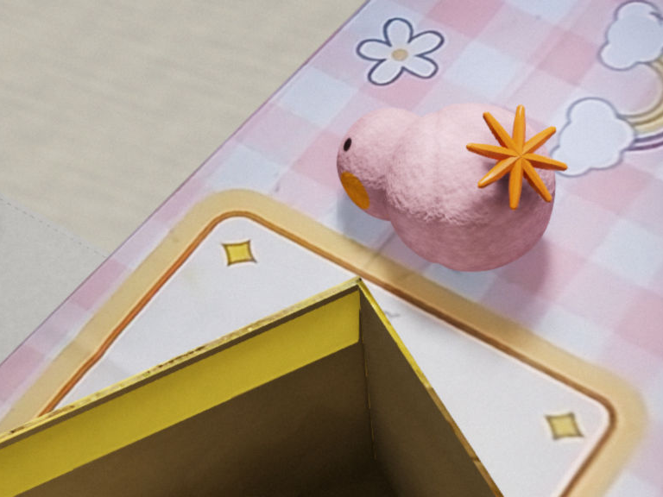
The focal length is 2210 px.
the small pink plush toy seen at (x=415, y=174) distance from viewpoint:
85.1 centimeters.
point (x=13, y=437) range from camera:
71.3 centimeters.
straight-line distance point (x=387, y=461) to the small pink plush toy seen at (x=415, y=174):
11.4 centimeters.
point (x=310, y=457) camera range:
80.9 centimeters.
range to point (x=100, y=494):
76.1 centimeters.
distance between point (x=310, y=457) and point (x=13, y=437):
13.6 centimeters.
